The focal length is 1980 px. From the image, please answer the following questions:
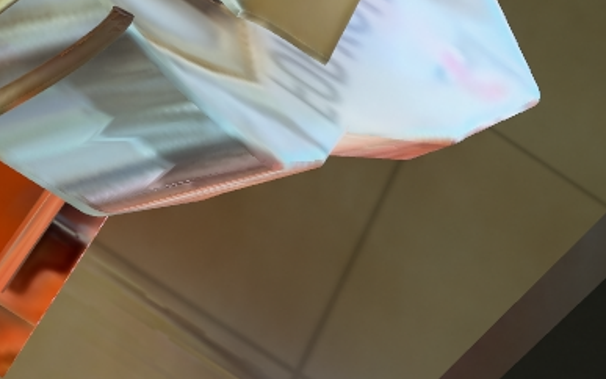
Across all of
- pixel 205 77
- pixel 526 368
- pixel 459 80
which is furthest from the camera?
pixel 459 80

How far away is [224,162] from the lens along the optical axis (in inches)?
24.01

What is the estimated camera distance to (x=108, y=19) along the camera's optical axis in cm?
58.4

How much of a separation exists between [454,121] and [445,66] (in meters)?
0.029

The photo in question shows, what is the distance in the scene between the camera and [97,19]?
1.948 feet

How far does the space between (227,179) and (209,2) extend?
0.319 ft

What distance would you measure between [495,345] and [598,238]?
66 millimetres

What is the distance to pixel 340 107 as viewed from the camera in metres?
0.683

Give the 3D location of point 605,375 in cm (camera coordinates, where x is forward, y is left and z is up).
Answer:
(65.9, -10.1, -6.2)

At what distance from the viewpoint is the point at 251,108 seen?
24.84 inches

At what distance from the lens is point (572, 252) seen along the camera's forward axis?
0.691m

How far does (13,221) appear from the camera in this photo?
3.347 feet

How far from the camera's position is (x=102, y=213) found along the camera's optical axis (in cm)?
63.3

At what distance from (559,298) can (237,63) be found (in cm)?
13.5

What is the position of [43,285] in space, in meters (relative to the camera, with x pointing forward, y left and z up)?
(0.616, 0.081, -0.030)

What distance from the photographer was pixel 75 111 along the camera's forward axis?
61.1cm

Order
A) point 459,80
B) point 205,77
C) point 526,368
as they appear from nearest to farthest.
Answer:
point 205,77, point 526,368, point 459,80

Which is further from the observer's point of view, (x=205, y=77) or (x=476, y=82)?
(x=476, y=82)

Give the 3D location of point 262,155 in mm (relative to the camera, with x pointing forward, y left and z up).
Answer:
(608, 13, 10)

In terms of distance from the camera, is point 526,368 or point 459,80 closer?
point 526,368

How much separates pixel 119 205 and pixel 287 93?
7.5 centimetres

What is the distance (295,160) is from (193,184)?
1.32 inches
